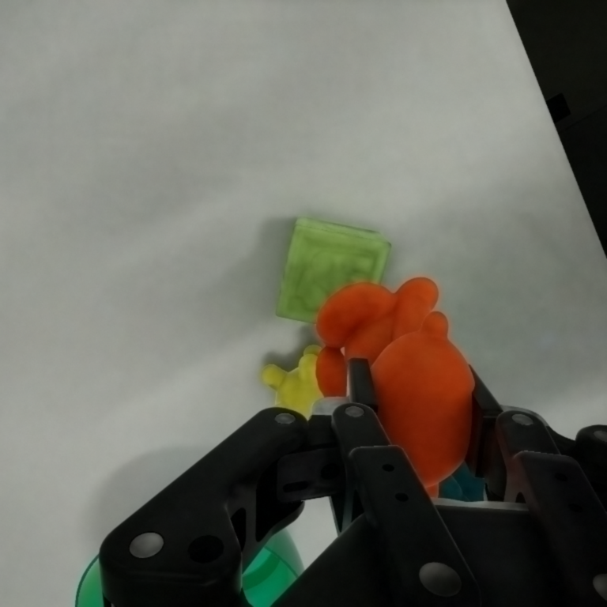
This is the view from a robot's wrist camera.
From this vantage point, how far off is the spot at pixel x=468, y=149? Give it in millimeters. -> 294 mm
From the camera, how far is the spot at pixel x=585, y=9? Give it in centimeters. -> 82.3 cm
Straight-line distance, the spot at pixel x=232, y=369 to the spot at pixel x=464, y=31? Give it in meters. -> 0.258 m
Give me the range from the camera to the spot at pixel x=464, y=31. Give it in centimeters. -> 27.6 cm
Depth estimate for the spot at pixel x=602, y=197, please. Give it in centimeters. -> 71.9 cm
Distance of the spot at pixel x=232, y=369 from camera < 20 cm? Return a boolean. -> False
